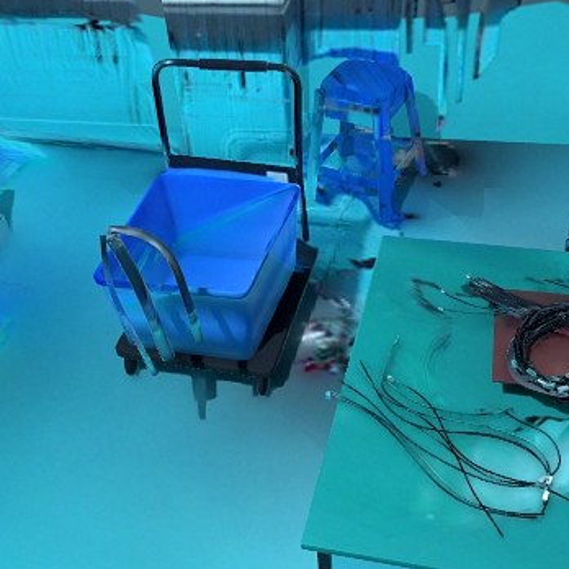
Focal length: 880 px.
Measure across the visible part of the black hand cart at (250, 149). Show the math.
True size ≈ 46.7 cm
Opposite edges: (163, 153), (302, 147)
Size in the image = √((302 - 163)² + (153 - 147)²) = 139 px
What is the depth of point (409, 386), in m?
1.710
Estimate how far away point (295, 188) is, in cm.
277.5
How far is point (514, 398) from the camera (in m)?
1.673
